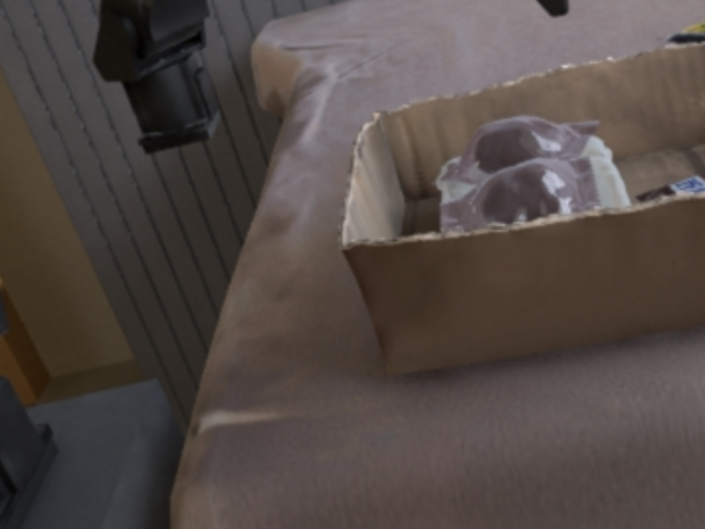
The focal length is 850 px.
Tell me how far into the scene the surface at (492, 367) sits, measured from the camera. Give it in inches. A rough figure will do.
15 in.
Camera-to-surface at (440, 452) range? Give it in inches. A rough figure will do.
14 in.
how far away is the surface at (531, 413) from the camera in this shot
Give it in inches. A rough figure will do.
14 in.
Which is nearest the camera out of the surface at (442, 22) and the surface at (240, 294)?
The surface at (240, 294).
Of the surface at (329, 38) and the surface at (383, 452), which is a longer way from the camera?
The surface at (329, 38).
